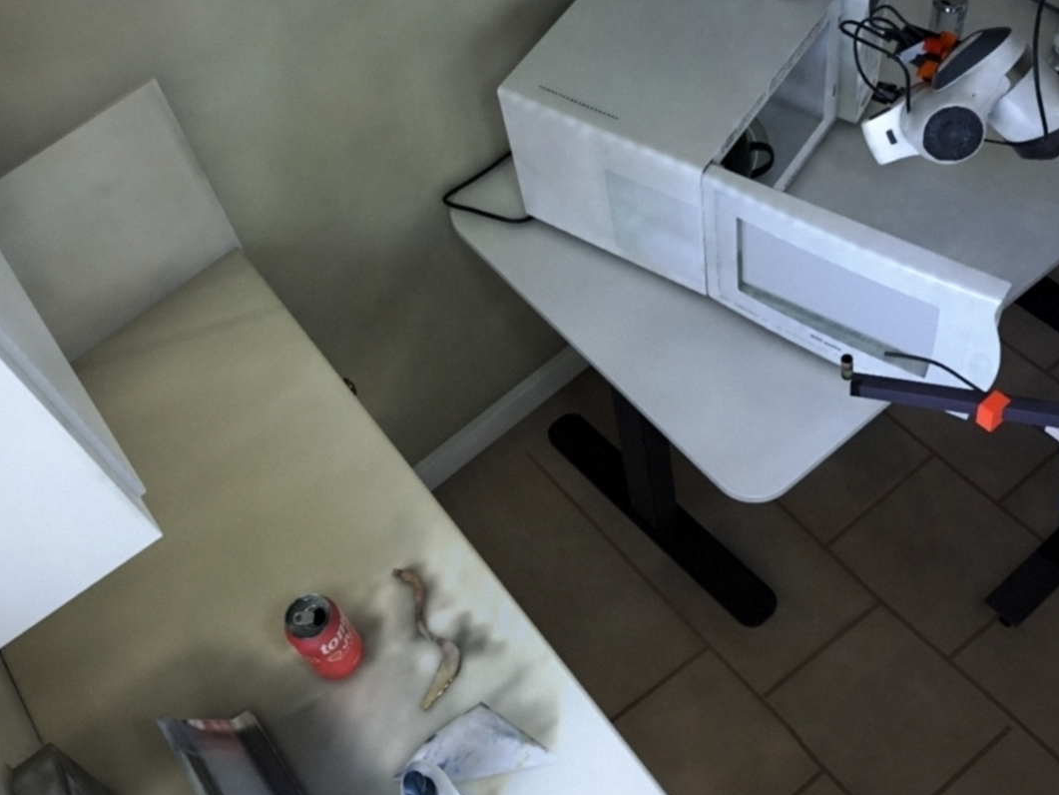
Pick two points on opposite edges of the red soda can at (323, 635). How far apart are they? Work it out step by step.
Actual size: about 6.4 cm
Opposite edges: (301, 655), (345, 617)
Size in pixels = sqrt((345 - 301)^2 + (655 - 617)^2) = 58 px
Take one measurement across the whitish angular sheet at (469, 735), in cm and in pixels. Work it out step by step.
Actual size: about 7.2 cm
Opposite edges: (465, 713), (478, 777)
Size in pixels = sqrt((478 - 465)^2 + (777 - 713)^2) = 65 px
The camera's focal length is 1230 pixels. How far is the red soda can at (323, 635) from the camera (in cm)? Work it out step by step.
Distance = focal length * actual size / size in pixels = 1230 * 6.4 / 58 = 135.7 cm
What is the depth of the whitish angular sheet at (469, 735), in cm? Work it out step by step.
Distance = focal length * actual size / size in pixels = 1230 * 7.2 / 65 = 136.2 cm
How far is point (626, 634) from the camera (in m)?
2.44
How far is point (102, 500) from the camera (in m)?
1.15
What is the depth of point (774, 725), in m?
2.29
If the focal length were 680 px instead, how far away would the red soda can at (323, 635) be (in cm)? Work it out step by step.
Distance = focal length * actual size / size in pixels = 680 * 6.4 / 58 = 75.0 cm
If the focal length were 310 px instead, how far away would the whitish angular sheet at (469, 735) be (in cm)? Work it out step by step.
Distance = focal length * actual size / size in pixels = 310 * 7.2 / 65 = 34.3 cm
